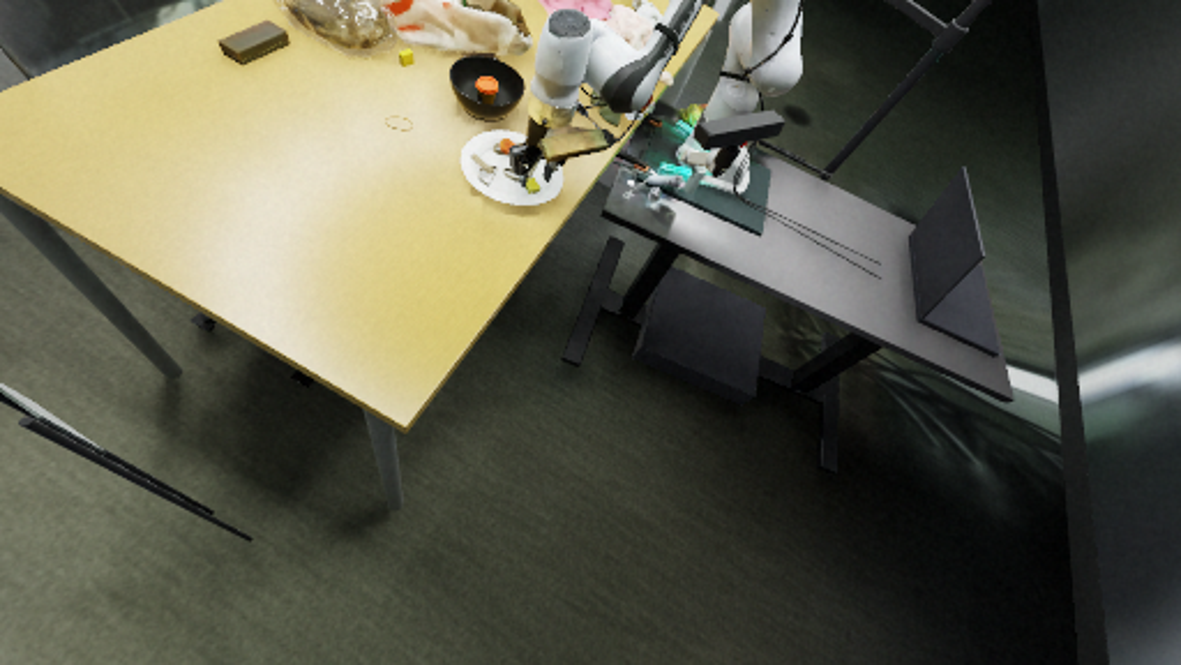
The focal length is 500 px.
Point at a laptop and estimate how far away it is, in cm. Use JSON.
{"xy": [946, 262], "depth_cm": 133.4}
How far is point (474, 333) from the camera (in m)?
0.90
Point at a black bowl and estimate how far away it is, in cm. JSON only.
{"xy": [508, 100], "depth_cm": 121.4}
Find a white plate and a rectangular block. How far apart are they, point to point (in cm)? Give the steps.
White plate: at (508, 188), depth ≈ 109.0 cm
Rectangular block: at (266, 31), depth ≈ 107.5 cm
Gap across the image ≈ 61.5 cm
Depth gap = 109.0 - 107.5 = 1.5 cm
Total distance = √(gap across the image² + depth gap²) = √(61.5² + 1.5²) = 61.5 cm
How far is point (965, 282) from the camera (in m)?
1.53
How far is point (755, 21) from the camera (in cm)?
106.8
